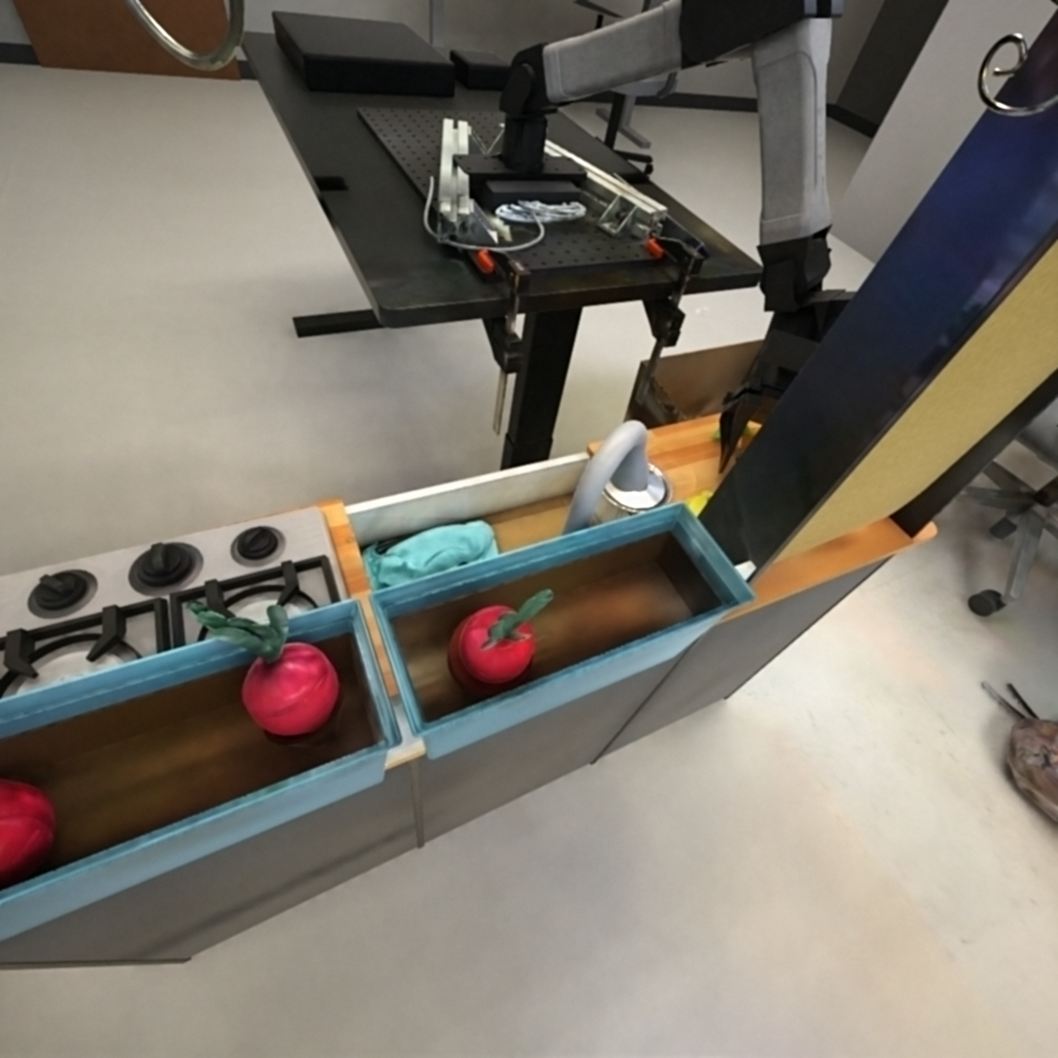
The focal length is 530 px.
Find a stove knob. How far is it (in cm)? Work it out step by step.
Pixel: (174, 569)
Edge pixels: (164, 545), (164, 586)
Size in the image = 586 - 545 = 41 px
Physical size ≈ 3.9 cm
Distance from the camera = focal length × physical size / size in the image = 530 × 3.9 / 41 = 50.4 cm
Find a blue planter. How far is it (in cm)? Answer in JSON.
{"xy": [643, 593], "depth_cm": 45.4}
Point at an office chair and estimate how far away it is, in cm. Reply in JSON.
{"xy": [1016, 496], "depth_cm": 147.0}
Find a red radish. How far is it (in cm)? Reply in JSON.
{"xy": [296, 692], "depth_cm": 29.4}
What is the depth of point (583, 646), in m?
0.416
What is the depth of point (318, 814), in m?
0.495
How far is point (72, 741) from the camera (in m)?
0.310
